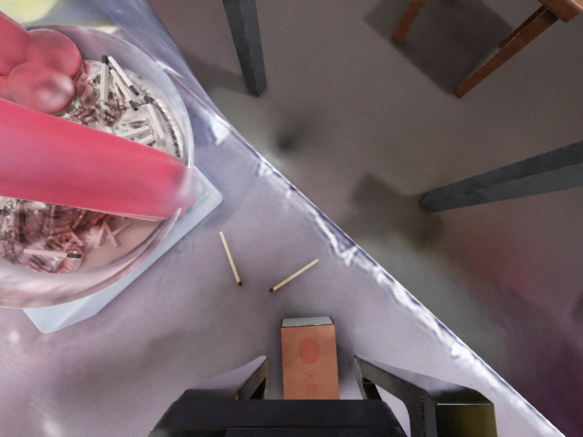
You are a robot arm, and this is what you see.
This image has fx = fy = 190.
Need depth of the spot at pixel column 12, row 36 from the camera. 3.6 inches
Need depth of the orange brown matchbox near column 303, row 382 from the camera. 4.8 inches
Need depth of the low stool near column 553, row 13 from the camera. 15.1 inches
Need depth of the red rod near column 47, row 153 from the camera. 1.8 inches
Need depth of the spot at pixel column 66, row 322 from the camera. 4.5 inches
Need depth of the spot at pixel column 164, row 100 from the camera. 4.4 inches
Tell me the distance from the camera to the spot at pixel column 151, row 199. 3.0 inches
